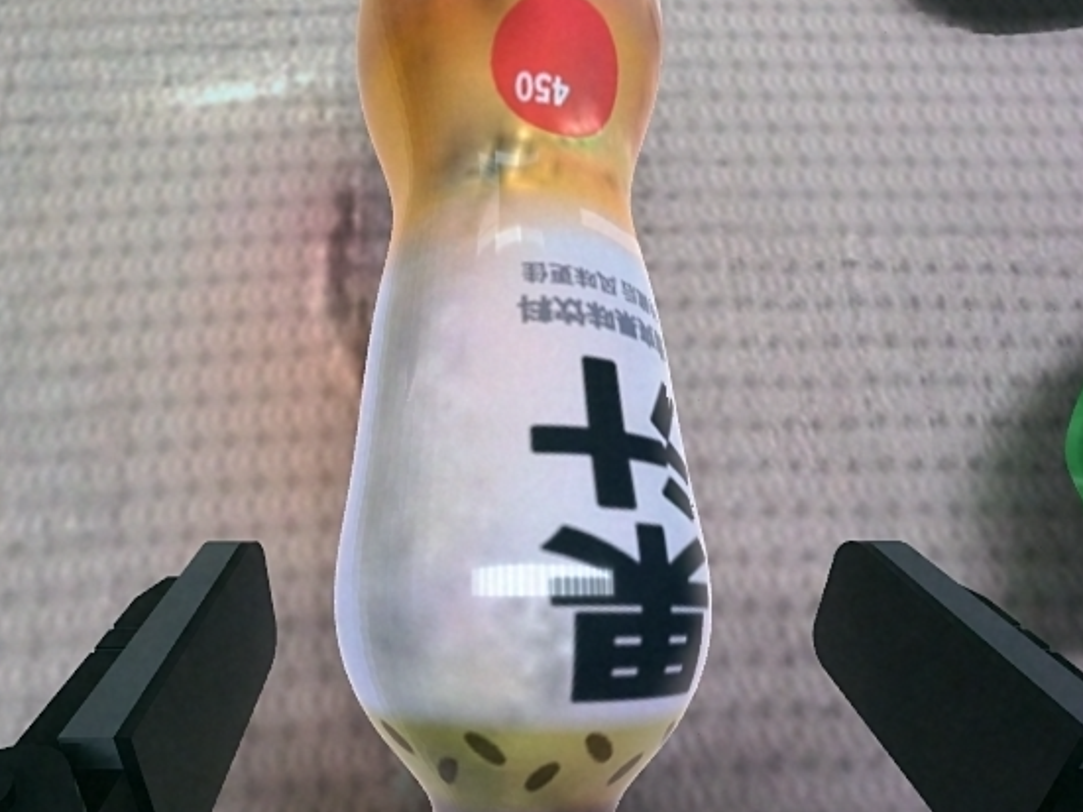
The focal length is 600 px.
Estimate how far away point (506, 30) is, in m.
0.103
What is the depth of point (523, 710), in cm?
7.7
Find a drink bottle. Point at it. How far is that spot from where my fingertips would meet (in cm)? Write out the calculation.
Where the fingertips would meet: at (543, 571), depth ≈ 9.7 cm
Drink bottle: at (510, 85), depth ≈ 10.4 cm
Ahead = object depth - fingertip depth = 10.4 - 9.7 = 0.7 cm
Right of the fingertips ≈ -0.5 cm
Down from the fingertips ≈ -8.3 cm
Straight-line distance = sqrt(ahead^2 + right^2 + down^2) = sqrt(0.7^2 + (-0.5)^2 + (-8.3)^2) = 8.3 cm
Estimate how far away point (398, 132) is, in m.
0.116
